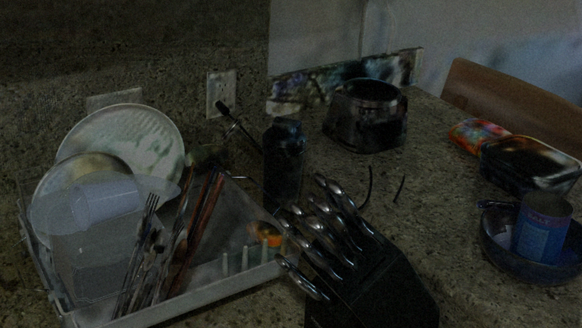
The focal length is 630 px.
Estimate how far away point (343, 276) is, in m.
0.93
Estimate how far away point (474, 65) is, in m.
1.65
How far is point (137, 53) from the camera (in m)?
1.27
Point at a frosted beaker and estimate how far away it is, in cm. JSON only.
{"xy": [109, 201], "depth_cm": 99.3}
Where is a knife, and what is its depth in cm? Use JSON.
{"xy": [317, 257], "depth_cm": 88.9}
